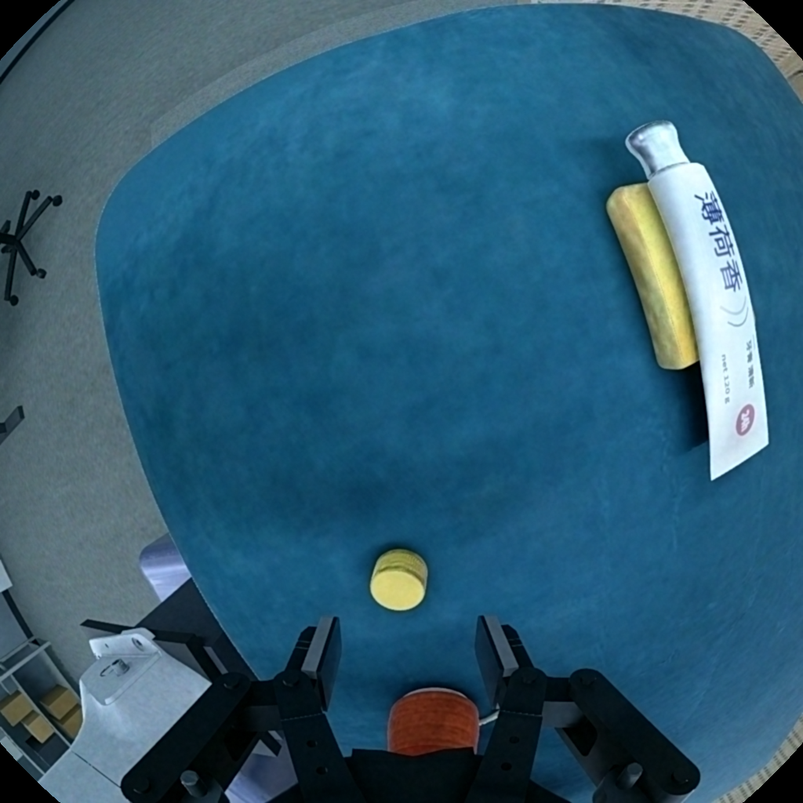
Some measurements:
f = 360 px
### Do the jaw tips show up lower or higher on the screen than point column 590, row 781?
Higher

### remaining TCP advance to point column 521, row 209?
0.045 m

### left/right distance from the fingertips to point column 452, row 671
Right: 0.033 m

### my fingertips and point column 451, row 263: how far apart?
0.176 m

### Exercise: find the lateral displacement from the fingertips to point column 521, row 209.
Right: 0.061 m

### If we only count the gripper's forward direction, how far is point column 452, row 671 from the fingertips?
0.073 m

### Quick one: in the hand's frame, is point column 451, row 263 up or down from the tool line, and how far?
Up: 0.166 m

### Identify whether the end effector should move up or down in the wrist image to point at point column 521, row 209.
Up

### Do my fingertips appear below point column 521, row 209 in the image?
Yes

